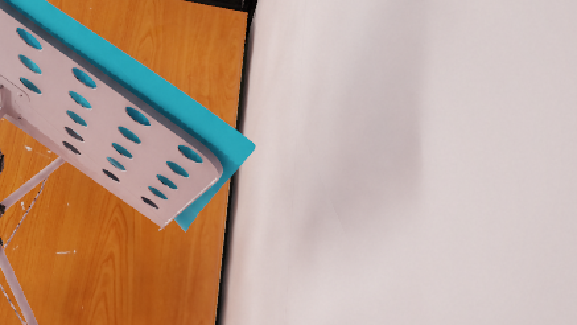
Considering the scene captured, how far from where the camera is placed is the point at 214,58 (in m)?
1.419

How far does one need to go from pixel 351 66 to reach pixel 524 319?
37.6cm

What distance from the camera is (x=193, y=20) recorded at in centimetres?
145.6

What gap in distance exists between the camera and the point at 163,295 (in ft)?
3.737

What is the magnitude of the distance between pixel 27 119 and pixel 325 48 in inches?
12.83

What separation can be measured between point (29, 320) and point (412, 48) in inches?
26.87

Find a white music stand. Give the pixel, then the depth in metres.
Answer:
(44,112), 0.548 metres

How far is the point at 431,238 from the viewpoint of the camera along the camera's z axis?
1.263 ft

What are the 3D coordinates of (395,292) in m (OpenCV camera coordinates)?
(0.064, 0.080, 0.420)

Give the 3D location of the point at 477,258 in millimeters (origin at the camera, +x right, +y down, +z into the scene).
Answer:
(88, 46, 330)

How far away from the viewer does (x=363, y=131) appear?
55.1 centimetres

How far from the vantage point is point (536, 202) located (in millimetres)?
291

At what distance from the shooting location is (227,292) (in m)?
1.184

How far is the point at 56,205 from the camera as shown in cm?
116.9
